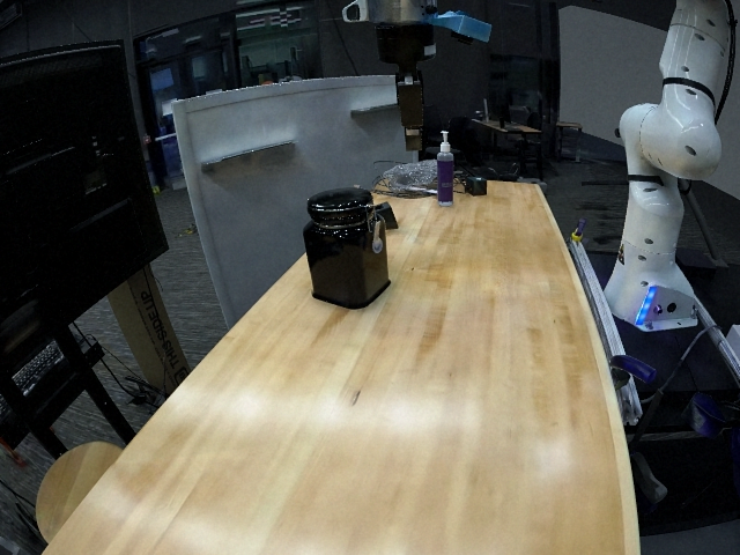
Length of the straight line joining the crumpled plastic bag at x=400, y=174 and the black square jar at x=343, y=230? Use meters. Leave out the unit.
0.660
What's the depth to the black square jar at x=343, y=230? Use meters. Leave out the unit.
0.547
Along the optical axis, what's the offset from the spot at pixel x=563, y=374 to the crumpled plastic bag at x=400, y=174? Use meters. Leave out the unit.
0.711
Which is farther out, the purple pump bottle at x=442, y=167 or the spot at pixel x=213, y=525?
purple pump bottle at x=442, y=167
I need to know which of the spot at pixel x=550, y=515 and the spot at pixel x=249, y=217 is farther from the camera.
spot at pixel x=249, y=217
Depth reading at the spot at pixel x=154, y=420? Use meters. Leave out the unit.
0.396
